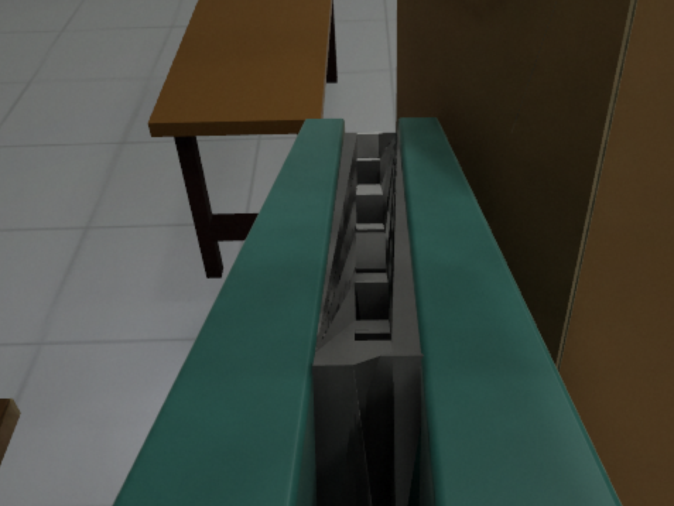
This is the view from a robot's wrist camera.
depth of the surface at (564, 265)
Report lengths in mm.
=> 62
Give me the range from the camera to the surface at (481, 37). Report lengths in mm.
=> 68
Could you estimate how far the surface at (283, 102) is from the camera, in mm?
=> 1421
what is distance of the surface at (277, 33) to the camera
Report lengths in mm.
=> 1658
